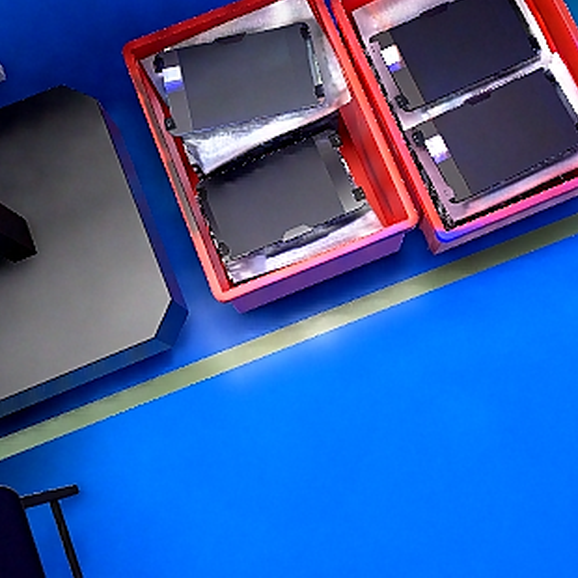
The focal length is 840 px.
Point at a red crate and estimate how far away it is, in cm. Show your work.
Pixel: (392, 206)
Opposite edges: (218, 9), (325, 279)
Span in pixels = sqrt((325 - 218)^2 + (279 - 9)^2) = 290 px
True span: about 62.9 cm
Depth = focal length * true span / span in pixels = 840 * 62.9 / 290 = 182.2 cm
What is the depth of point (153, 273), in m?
1.770
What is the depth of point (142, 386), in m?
1.958
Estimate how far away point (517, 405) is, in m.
1.931
